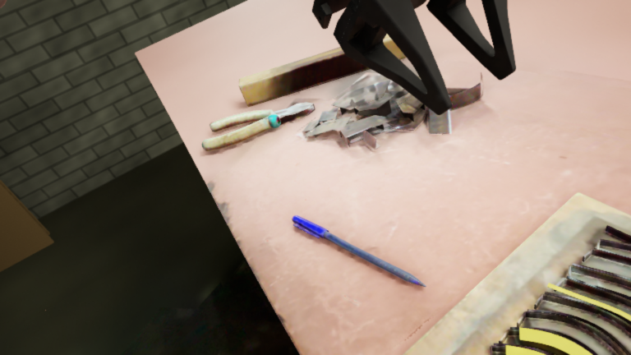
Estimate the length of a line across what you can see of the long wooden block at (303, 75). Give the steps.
Real size ≈ 4.4 cm
Edge pixels: (298, 60), (307, 88)
Size in the image = √((307 − 298)² + (88 − 60)²) = 29 px
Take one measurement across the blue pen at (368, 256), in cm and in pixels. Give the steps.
Real size ≈ 10.9 cm
Edge pixels: (323, 234), (426, 286)
Size in the image = √((426 − 323)² + (286 − 234)²) = 115 px
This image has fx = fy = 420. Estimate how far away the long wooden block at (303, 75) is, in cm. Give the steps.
Distance = focal length × real size / size in the image = 420 × 4.4 / 29 = 63.7 cm
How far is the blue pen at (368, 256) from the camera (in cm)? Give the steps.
Distance = focal length × real size / size in the image = 420 × 10.9 / 115 = 39.8 cm
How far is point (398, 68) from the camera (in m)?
0.254
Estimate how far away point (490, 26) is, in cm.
24.3
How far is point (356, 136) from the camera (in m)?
0.517
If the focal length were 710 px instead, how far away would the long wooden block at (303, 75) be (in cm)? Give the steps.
Distance = focal length × real size / size in the image = 710 × 4.4 / 29 = 107.7 cm
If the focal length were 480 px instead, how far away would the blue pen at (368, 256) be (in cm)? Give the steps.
Distance = focal length × real size / size in the image = 480 × 10.9 / 115 = 45.5 cm
